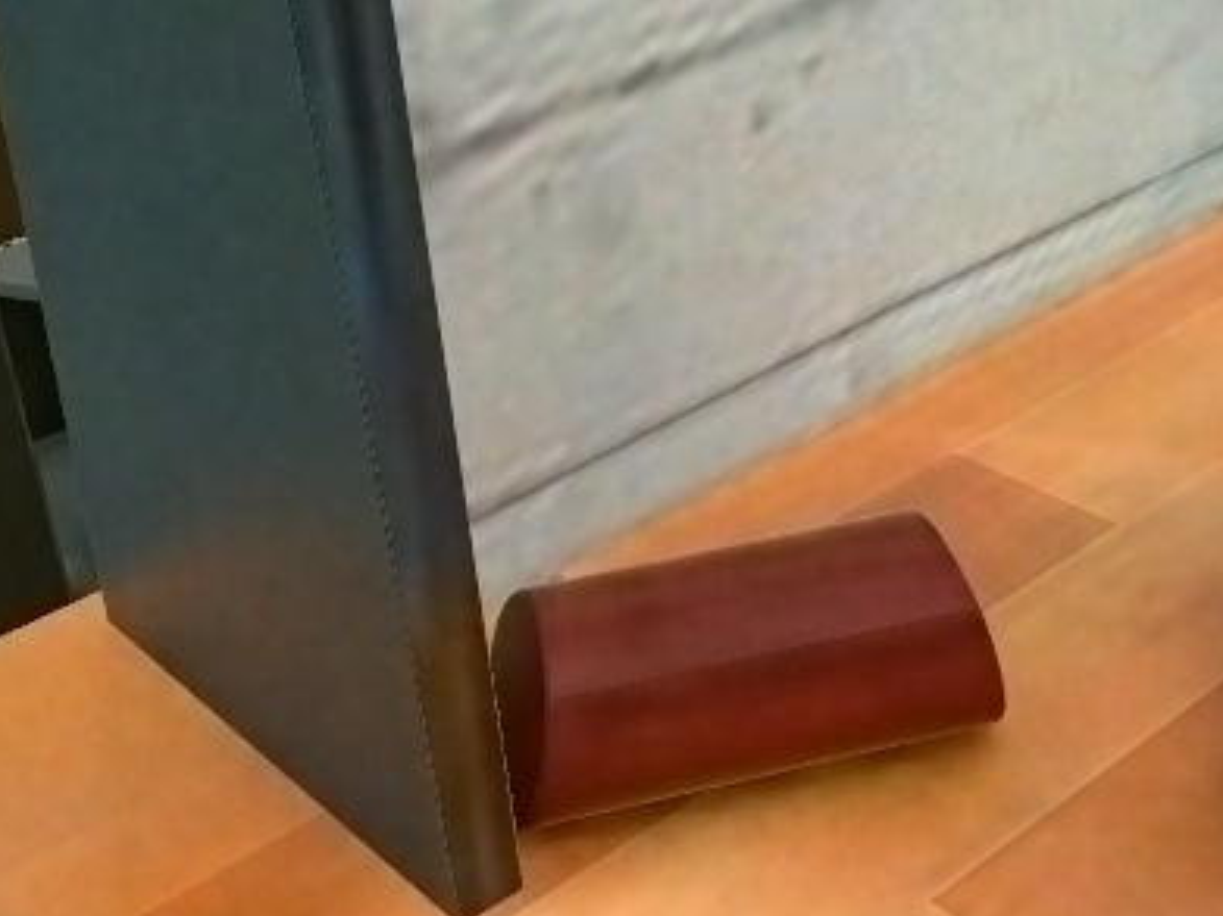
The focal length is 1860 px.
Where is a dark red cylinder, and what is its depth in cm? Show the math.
Position in the image: (849, 614)
Edge pixels: (713, 549), (764, 774)
Apparent span = √((764 − 713)² + (774 − 549)²) = 231 px
Real span ≈ 2.7 cm
Depth = focal length × real span ÷ apparent span = 1860 × 2.7 ÷ 231 = 21.7 cm
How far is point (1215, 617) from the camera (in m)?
0.24
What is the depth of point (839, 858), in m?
0.21
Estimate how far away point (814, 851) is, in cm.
21.3
